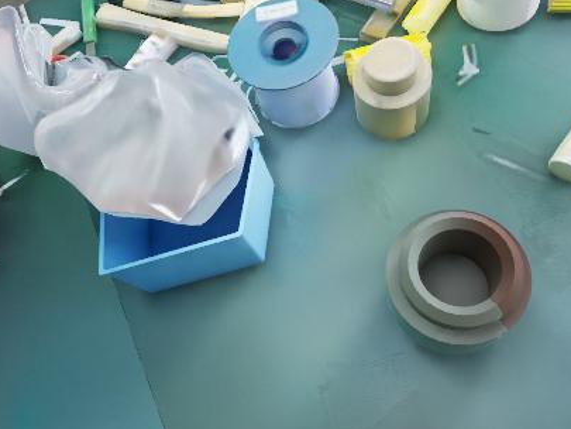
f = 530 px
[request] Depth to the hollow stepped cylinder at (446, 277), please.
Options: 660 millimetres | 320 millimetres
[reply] 660 millimetres
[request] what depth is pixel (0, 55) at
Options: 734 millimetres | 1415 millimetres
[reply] 734 millimetres
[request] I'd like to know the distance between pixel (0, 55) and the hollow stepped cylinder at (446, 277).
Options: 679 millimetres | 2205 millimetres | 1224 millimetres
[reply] 679 millimetres
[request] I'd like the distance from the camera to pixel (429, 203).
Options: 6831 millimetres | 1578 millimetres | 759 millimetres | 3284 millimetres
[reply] 759 millimetres
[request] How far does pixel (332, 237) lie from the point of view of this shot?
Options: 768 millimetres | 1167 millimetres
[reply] 768 millimetres
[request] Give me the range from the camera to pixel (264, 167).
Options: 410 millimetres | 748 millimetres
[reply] 748 millimetres
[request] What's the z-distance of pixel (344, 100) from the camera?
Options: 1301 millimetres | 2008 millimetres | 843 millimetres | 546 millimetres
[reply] 843 millimetres
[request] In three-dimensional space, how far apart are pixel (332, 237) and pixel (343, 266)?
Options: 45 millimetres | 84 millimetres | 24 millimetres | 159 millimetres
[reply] 45 millimetres
